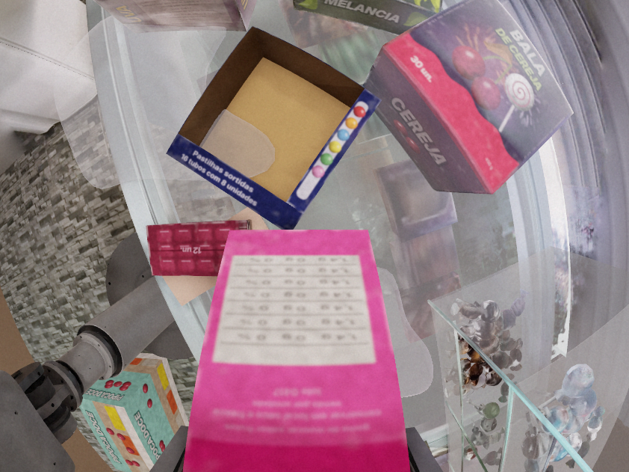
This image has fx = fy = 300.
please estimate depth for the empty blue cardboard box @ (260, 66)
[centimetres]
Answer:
24.9
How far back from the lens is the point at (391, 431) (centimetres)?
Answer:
5.9
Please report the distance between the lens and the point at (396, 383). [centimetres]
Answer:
6.9
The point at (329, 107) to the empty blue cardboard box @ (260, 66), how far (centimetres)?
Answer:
7.9
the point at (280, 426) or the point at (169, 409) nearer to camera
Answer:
point at (280, 426)
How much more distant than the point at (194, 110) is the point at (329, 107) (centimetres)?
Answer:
5.7
